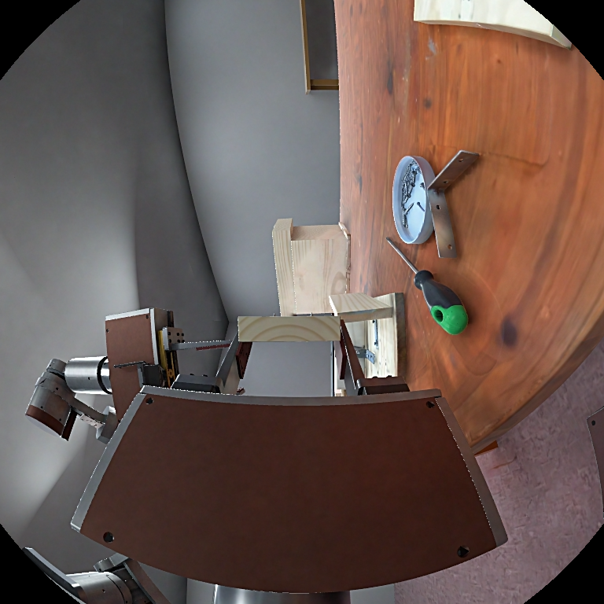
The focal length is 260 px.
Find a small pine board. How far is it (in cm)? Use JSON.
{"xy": [251, 331], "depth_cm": 15.3}
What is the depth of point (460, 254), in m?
0.178
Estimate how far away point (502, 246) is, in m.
0.125
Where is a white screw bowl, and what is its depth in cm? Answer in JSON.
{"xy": [420, 222], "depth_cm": 24.5}
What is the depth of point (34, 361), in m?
0.995
